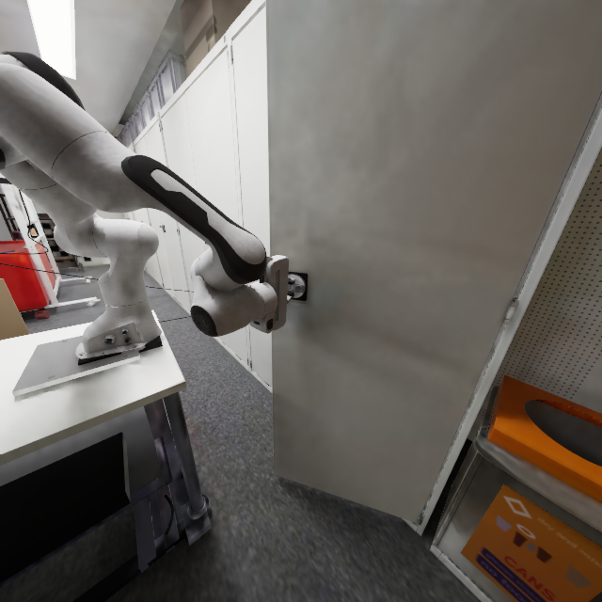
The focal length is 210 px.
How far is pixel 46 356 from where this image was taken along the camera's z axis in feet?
2.095

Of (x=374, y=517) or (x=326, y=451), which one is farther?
(x=374, y=517)

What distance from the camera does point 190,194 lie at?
345 mm

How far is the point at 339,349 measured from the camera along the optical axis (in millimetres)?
687

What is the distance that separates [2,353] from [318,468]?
3.888 ft

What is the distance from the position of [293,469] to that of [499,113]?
4.326 feet

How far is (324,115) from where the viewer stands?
485 millimetres

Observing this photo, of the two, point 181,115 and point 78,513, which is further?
point 181,115

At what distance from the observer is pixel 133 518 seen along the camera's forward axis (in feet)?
2.924

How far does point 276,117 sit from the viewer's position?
511 mm

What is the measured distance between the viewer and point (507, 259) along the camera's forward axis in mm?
488

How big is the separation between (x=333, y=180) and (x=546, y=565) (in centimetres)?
116.7

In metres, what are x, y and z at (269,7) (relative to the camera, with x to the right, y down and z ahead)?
(-0.066, -0.611, 0.446)

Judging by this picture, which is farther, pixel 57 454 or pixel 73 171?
pixel 57 454

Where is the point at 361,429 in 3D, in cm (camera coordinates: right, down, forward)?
(22.0, 46.5, 77.6)

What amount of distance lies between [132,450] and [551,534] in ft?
4.341

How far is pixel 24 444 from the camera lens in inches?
16.59
